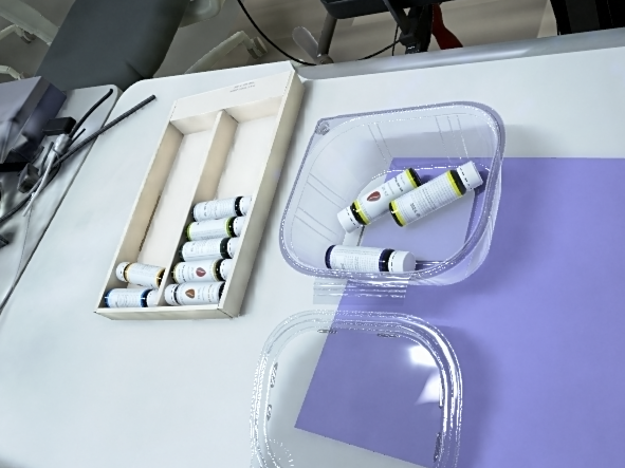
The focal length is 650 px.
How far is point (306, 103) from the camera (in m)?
0.712
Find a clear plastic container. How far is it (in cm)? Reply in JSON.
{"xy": [349, 387], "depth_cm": 48.3}
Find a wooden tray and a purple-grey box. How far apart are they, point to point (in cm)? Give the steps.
Wooden tray: at (250, 151), depth ≈ 71.7 cm
Purple-grey box: at (39, 115), depth ≈ 97.3 cm
Gap in the image plane ≈ 37.1 cm
Depth gap = 97.3 - 71.7 = 25.6 cm
Total distance = sqrt(gap in the image plane^2 + depth gap^2) = sqrt(37.1^2 + 25.6^2) = 45.1 cm
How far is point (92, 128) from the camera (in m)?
0.923
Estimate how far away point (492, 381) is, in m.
0.458
